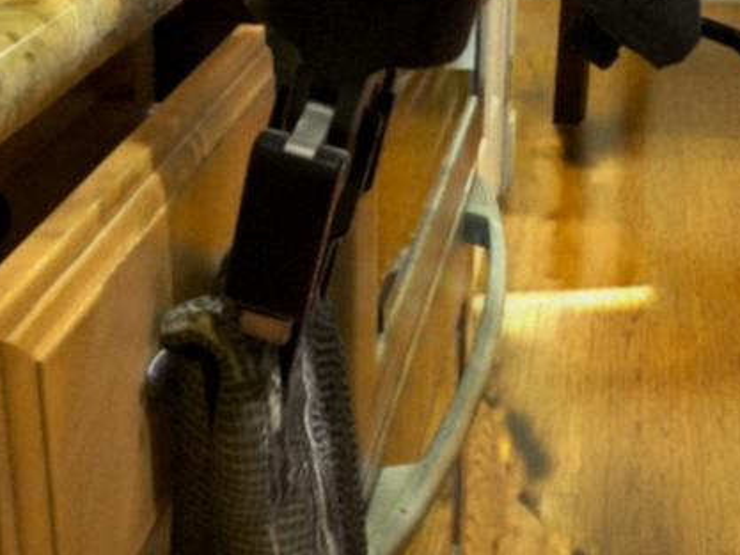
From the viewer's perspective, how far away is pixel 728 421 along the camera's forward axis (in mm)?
2223

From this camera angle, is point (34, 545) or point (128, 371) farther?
point (128, 371)

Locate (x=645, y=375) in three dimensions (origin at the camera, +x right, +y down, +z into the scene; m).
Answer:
(0.413, 0.147, 2.357)

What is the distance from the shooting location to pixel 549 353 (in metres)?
2.42

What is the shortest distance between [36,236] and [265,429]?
4.20 inches

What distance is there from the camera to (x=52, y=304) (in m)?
0.42

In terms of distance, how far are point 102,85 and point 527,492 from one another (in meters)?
1.47

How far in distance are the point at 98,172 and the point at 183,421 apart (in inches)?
3.51

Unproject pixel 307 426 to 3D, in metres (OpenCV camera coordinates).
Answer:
(-0.022, 0.052, 0.540)

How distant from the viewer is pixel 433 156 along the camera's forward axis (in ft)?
3.71

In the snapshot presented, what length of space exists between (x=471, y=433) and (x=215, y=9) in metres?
1.51

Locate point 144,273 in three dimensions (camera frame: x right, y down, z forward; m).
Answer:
(-0.072, -0.001, 0.496)

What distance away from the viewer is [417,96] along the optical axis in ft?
3.34

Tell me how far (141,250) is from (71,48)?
2.66 inches

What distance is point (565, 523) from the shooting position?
6.450ft

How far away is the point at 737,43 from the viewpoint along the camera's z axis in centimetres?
56.7

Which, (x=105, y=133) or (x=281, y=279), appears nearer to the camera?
(x=281, y=279)

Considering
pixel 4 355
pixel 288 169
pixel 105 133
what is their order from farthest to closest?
pixel 105 133 → pixel 288 169 → pixel 4 355

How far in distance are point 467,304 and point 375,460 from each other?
54.6 cm

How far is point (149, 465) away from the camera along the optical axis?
20.31 inches

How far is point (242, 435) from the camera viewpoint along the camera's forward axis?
502 millimetres

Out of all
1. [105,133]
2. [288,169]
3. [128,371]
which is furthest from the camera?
[105,133]
